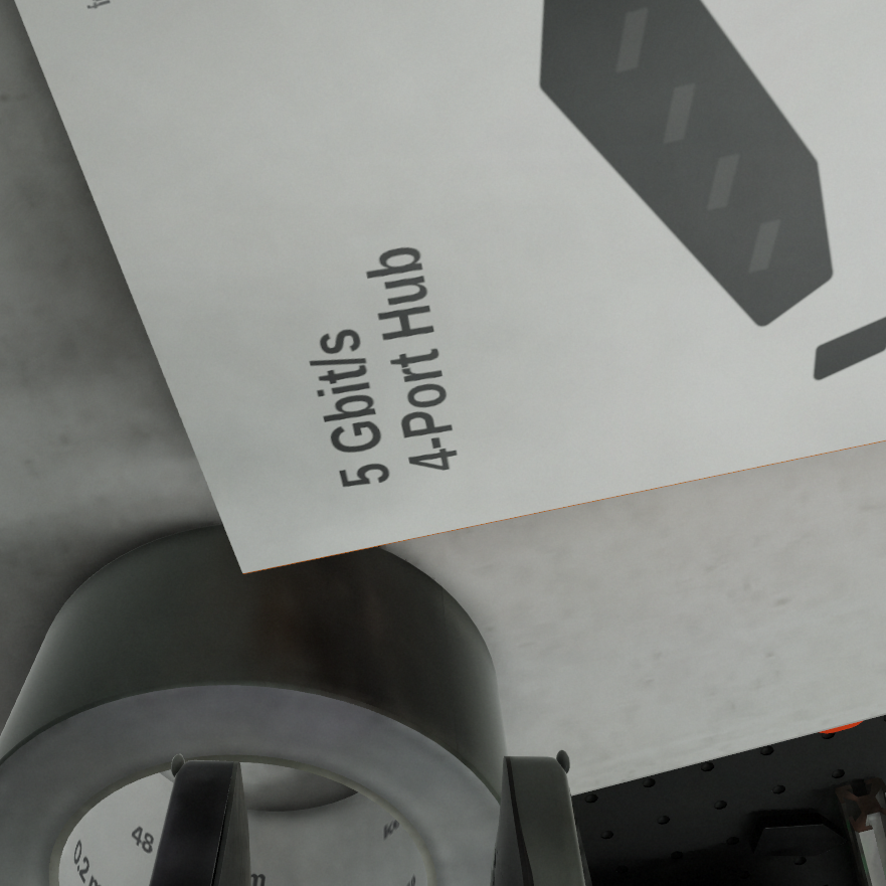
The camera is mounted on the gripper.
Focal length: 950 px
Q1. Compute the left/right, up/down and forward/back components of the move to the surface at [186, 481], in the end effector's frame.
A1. 4 cm to the left, 2 cm down and 10 cm forward

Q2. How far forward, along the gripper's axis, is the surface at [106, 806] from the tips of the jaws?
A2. 7 cm

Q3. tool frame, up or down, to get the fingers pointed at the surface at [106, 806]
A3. Down

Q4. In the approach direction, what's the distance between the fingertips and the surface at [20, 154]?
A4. 10 cm

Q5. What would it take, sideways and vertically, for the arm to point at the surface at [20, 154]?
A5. 7 cm to the left and 5 cm up

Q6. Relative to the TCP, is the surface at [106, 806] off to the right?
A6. No

